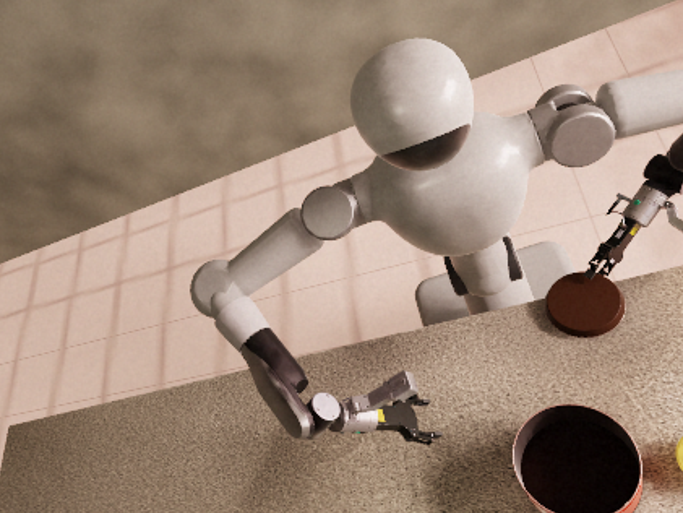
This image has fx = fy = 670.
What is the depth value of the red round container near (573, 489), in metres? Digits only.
1.37

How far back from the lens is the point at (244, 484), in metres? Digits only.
1.59

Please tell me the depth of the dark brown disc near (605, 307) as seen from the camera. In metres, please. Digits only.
1.51

